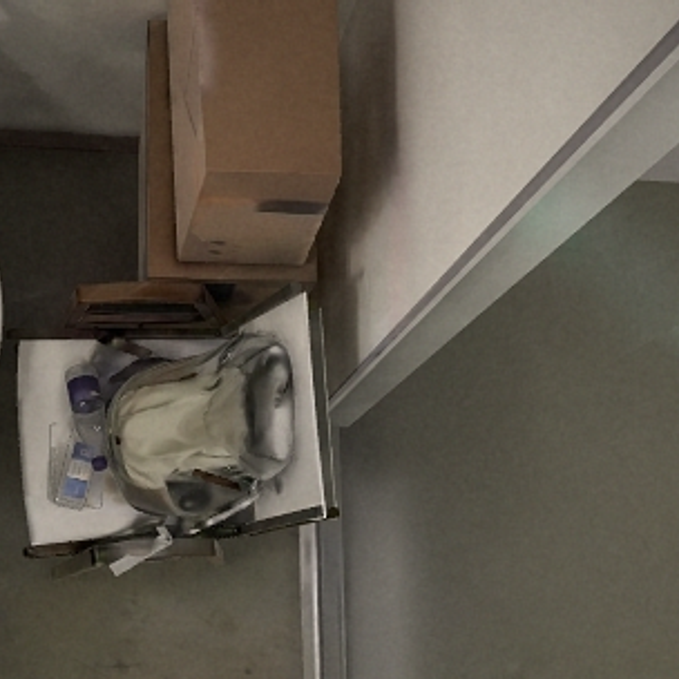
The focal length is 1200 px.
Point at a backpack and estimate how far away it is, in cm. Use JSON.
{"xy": [226, 396], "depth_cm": 230.9}
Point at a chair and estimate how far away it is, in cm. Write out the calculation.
Pixel: (141, 298)
Endpoints: (67, 304), (216, 304)
Apparent size = 216 - 67 = 149 px
True size ≈ 29.4 cm
Distance from the camera = focal length × true size / apparent size = 1200 × 29.4 / 149 = 236.8 cm
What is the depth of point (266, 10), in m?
1.93
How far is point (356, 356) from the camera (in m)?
2.44
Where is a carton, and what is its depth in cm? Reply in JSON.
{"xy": [242, 123], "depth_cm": 189.4}
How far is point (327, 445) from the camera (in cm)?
240.0
